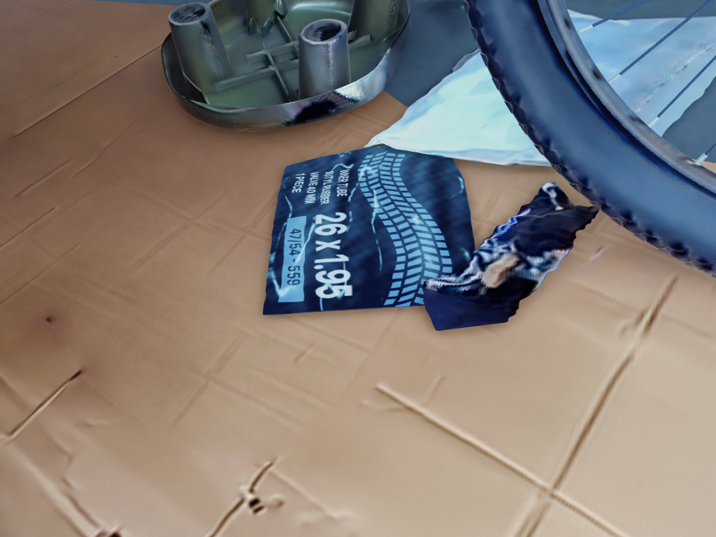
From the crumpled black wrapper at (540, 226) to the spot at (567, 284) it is 5.7cm.
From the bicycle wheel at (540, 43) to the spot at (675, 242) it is 19.1cm.
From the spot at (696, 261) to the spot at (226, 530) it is 41.8cm.
